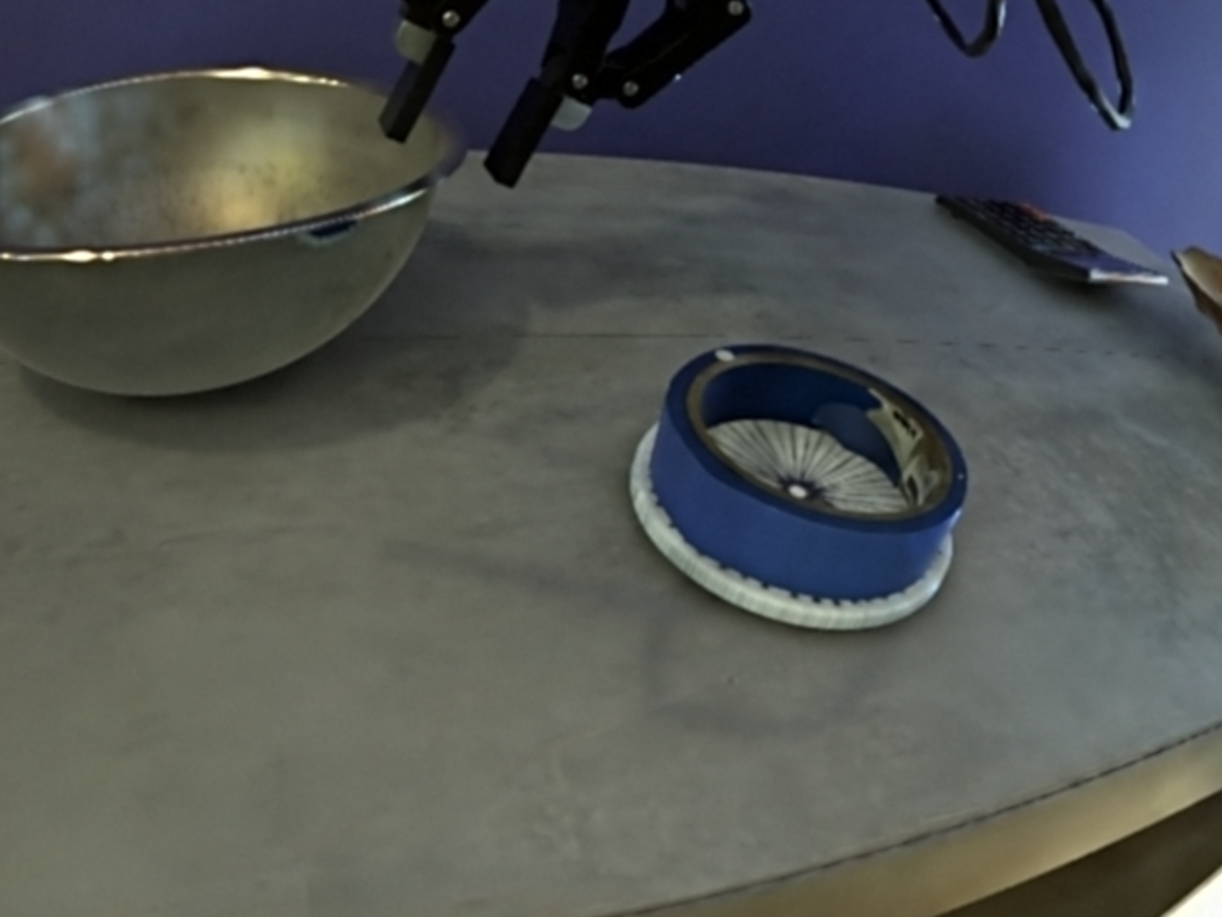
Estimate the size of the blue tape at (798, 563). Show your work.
True size ≈ 8.6 cm
Edge pixels: (659, 418), (951, 528)
Size in the image = √((951 − 659)² + (528 − 418)²) = 312 px
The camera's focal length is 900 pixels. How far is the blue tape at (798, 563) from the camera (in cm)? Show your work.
Distance from the camera = focal length × true size ÷ size in the image = 900 × 8.6 ÷ 312 = 24.8 cm
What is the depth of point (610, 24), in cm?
26.0
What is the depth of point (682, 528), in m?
0.247
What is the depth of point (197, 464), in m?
0.247
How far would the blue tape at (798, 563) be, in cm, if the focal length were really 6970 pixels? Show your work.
Distance from the camera = focal length × true size ÷ size in the image = 6970 × 8.6 ÷ 312 = 192.1 cm
